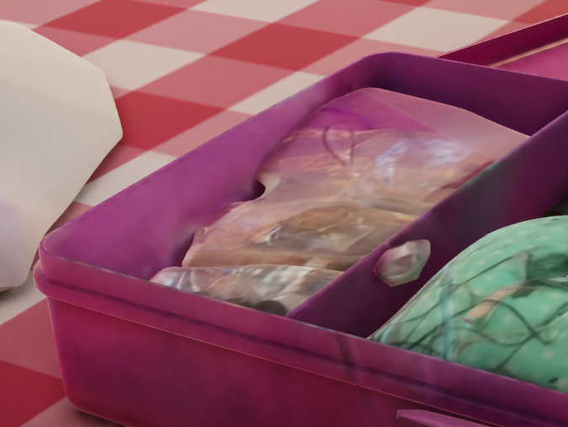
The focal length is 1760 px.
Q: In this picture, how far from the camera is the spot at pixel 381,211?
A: 18.5 in
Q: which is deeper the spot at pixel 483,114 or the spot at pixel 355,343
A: The spot at pixel 483,114
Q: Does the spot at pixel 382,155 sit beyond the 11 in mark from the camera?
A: Yes
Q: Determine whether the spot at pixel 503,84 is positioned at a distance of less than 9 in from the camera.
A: No
